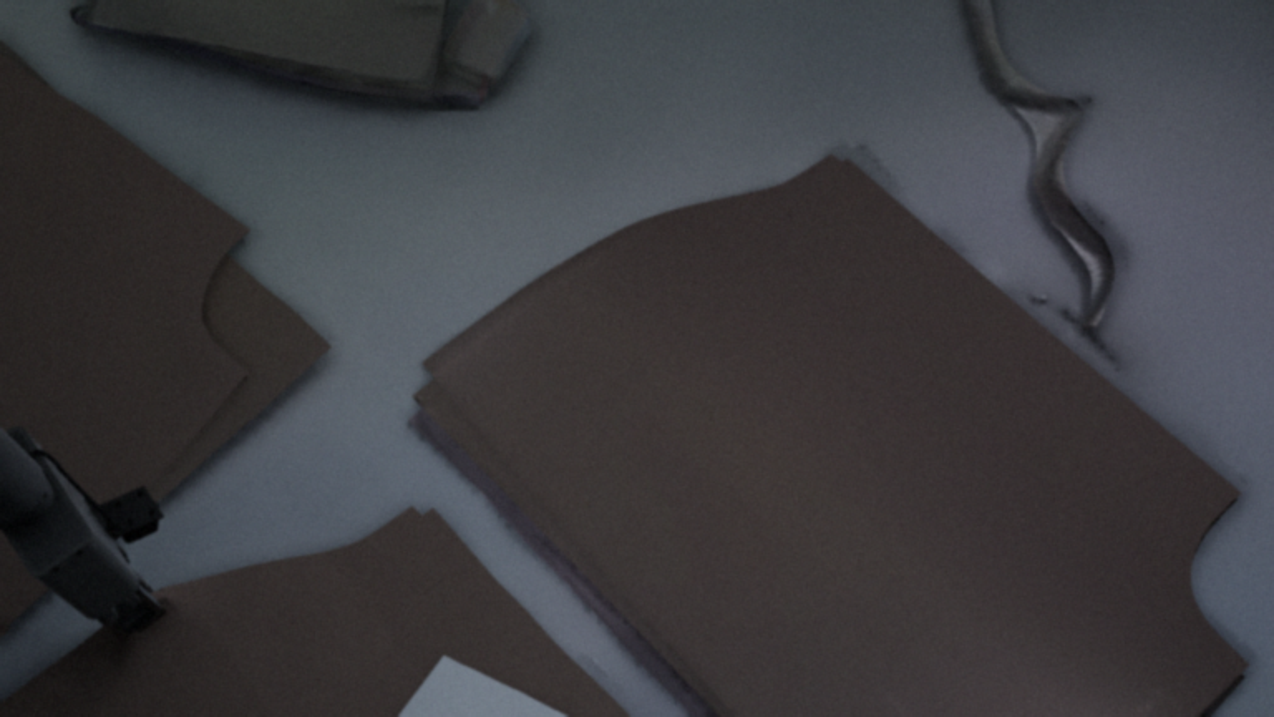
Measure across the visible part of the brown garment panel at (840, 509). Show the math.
Physical size ≈ 36.1 cm
Opposite edges: (681, 657), (1041, 323)
Apparent size = sqrt((1041 - 681)^2 + (657 - 323)^2) = 491 px
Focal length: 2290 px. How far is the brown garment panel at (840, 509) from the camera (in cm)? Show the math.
Depth = focal length * physical size / apparent size = 2290 * 36.1 / 491 = 168.4 cm
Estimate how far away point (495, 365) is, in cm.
169.2
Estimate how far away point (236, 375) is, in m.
1.685
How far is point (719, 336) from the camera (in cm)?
168.7
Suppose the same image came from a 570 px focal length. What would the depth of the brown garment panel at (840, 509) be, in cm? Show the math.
Depth = focal length * physical size / apparent size = 570 * 36.1 / 491 = 41.9 cm
